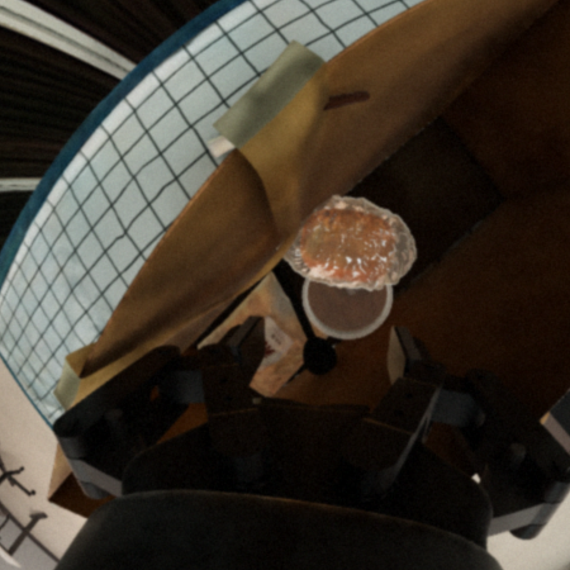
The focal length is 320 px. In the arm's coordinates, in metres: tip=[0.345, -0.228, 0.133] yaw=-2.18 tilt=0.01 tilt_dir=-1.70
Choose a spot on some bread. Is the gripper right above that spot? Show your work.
Bread: at (360, 256)
Spot straight below the gripper: (332, 285)
Offset right in the image ≈ 0.019 m
Offset up in the image ≈ 0.027 m
Image right, in the arm's axes = (cos(yaw), sin(yaw)) = (cos(-2.18), sin(-2.18)) = (-0.572, -0.820)
Image up, in the arm's axes = (-sin(yaw), cos(yaw)) = (0.820, -0.572)
Move = offset right * image right + offset up * image up = 0.019 * (-0.572, -0.820) + 0.027 * (0.820, -0.572) = (0.011, -0.031) m
Goal = tip + move = (0.345, -0.228) + (0.011, -0.031) = (0.356, -0.259) m
Length of the move = sqrt(0.011^2 + (-0.031)^2) = 0.033 m
Lined up (within 0.02 m)? 0.033 >= 0.02, so no
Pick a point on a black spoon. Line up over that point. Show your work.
Black spoon: at (313, 355)
Spot straight below the gripper: (332, 285)
Offset right in the image ≈ -0.016 m
Offset up in the image ≈ -0.081 m
Image right, in the arm's axes = (cos(yaw), sin(yaw)) = (cos(-2.18), sin(-2.18)) = (-0.572, -0.820)
Image up, in the arm's axes = (-sin(yaw), cos(yaw)) = (0.820, -0.572)
Move = offset right * image right + offset up * image up = -0.016 * (-0.572, -0.820) + (-0.081) * (0.820, -0.572) = (-0.057, 0.059) m
Goal = tip + move = (0.345, -0.228) + (-0.057, 0.059) = (0.288, -0.169) m
Length of the move = sqrt((-0.057)^2 + 0.059^2) = 0.082 m
Lined up already (within 0.02 m)? 0.082 >= 0.02, so no
